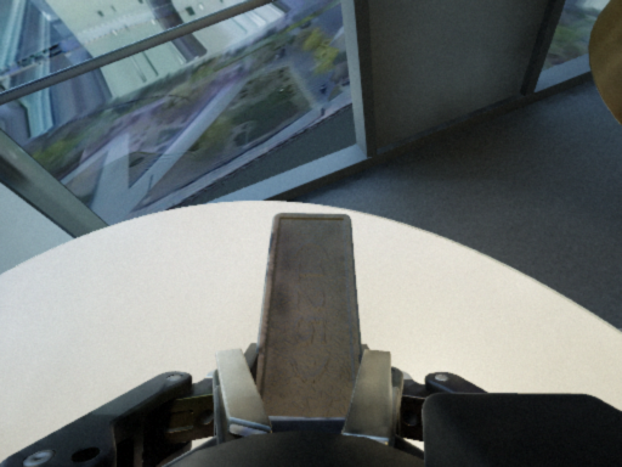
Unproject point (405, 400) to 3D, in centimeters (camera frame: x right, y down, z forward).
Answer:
(3.4, 6.0, 12.0)

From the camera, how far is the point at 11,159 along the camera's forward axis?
52.59 inches

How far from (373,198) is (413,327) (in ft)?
5.15

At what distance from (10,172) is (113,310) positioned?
1.40 metres

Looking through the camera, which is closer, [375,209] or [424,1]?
[424,1]

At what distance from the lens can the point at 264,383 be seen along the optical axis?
147 mm

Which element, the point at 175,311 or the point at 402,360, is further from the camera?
the point at 175,311

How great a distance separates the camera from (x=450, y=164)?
183.3cm

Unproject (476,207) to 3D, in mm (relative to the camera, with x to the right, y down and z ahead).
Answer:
(805, -127, 1635)

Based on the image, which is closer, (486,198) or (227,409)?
(227,409)

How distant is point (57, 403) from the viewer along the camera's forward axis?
293mm

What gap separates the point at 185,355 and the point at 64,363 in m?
0.12

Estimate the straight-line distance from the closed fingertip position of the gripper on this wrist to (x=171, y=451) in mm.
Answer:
76

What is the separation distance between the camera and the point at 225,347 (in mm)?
292

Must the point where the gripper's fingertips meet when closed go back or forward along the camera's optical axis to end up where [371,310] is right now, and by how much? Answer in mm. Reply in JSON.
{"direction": "forward", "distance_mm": 110}

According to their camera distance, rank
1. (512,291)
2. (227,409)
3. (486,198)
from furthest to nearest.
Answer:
(486,198)
(512,291)
(227,409)

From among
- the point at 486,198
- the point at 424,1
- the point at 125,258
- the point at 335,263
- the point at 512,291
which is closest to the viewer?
the point at 335,263

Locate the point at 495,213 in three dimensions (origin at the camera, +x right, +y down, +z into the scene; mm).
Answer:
(871, -95, 1594)

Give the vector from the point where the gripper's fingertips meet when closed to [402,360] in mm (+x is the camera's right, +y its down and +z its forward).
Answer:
(71, 30, 81)

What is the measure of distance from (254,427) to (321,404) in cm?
7.3

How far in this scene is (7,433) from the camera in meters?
0.29

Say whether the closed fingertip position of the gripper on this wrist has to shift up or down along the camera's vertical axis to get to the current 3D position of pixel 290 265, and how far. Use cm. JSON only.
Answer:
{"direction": "up", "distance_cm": 4.9}

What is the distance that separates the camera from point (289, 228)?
0.21 m

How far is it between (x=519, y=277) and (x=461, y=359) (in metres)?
0.09

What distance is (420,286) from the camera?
28.8 centimetres

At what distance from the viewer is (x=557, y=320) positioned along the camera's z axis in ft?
0.82

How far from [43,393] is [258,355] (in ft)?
0.91
